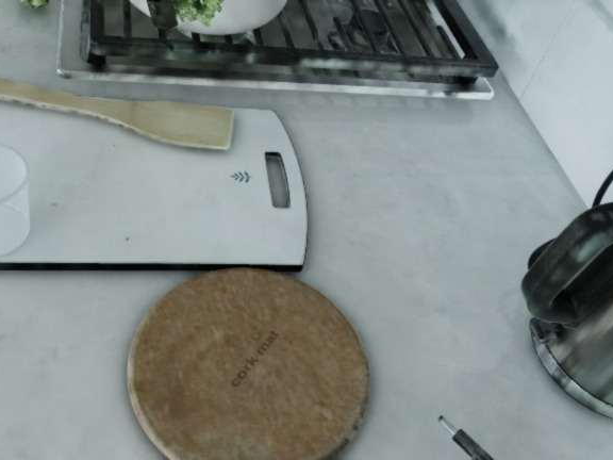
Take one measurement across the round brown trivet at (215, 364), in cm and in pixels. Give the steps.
Actual size ≈ 18.2 cm
Endpoints: (127, 364), (367, 364)
Size in pixels = 367 - 127 = 240 px
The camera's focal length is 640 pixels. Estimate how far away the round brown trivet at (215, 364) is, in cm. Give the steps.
Depth = focal length · actual size / size in pixels = 640 · 18.2 / 240 = 48.5 cm
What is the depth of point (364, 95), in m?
0.771
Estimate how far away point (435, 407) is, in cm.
51.0
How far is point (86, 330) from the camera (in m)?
0.487
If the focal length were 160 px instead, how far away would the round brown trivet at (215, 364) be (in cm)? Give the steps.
Depth = focal length · actual size / size in pixels = 160 · 18.2 / 240 = 12.1 cm
